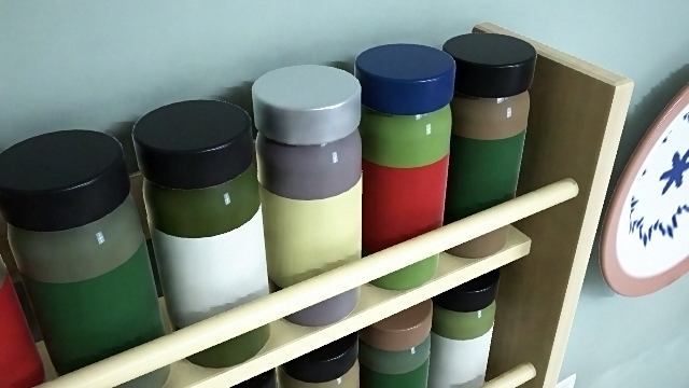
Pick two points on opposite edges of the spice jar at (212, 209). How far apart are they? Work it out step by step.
True size ~ 4.3 cm
Endpoints: (147, 221), (260, 201)
Size in the image = sqrt((260 - 147)**2 + (221 - 201)**2) = 115 px
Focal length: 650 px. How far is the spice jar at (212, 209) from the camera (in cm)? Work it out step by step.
Depth = focal length * true size / size in the image = 650 * 4.3 / 115 = 24.3 cm
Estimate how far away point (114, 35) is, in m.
0.251
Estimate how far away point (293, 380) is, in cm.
32.8
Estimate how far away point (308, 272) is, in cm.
28.1
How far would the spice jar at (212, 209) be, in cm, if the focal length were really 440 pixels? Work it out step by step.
Depth = focal length * true size / size in the image = 440 * 4.3 / 115 = 16.5 cm
